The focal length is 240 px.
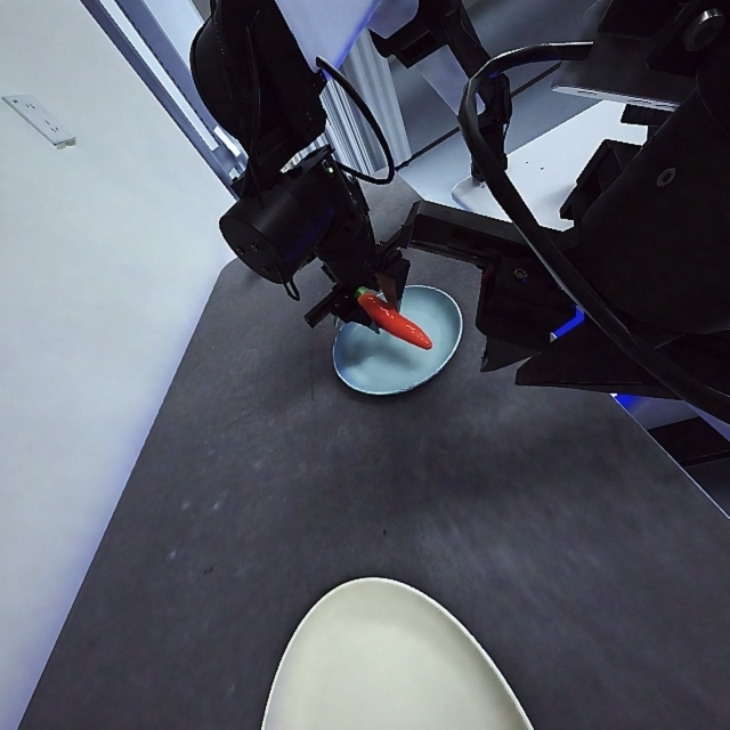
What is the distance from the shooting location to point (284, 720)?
186mm

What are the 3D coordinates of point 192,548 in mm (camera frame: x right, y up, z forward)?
(-238, -252, 330)

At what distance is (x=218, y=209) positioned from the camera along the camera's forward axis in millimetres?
1167

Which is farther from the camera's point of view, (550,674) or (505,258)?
(550,674)

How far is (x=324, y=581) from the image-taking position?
0.244 meters

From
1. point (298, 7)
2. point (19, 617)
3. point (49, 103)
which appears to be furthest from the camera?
point (49, 103)

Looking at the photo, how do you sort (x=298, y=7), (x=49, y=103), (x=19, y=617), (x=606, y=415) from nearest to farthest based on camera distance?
(x=298, y=7) → (x=606, y=415) → (x=19, y=617) → (x=49, y=103)

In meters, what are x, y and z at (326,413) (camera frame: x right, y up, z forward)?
(-0.057, -0.073, 0.359)

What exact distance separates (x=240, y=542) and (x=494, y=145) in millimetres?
801

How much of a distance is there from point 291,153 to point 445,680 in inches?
15.27

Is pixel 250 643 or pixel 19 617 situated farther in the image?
pixel 19 617

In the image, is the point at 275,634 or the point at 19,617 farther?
the point at 19,617

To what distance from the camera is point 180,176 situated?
3.284ft

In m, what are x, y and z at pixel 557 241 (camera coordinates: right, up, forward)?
(0.068, 0.044, 0.084)

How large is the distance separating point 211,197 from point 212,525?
4.629ft

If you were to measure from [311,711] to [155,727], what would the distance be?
19.1 centimetres

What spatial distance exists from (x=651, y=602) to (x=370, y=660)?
203mm

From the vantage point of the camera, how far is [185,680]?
24.8 cm

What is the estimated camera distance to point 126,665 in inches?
11.08

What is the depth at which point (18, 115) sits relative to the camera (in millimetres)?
550

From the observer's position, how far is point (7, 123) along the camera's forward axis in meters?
0.525

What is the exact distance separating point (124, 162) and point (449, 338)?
116.5cm

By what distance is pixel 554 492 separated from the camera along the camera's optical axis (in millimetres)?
208
